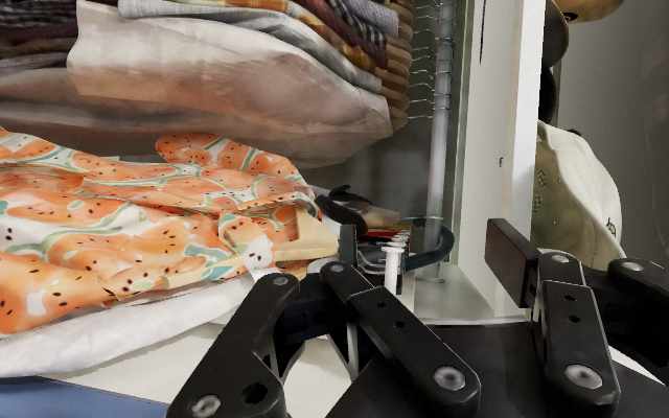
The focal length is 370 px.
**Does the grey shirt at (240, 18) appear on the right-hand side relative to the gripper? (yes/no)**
no

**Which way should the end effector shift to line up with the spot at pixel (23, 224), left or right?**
left

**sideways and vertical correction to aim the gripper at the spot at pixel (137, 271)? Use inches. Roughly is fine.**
8 to the left; 4 down

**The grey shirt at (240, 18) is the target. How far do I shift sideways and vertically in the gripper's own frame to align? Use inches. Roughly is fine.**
7 to the left; 5 up

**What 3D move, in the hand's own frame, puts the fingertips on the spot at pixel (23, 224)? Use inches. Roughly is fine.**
13 to the left; 2 down; 6 forward

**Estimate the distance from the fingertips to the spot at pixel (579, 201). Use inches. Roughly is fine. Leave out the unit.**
6

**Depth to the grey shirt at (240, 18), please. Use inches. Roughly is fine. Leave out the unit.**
18

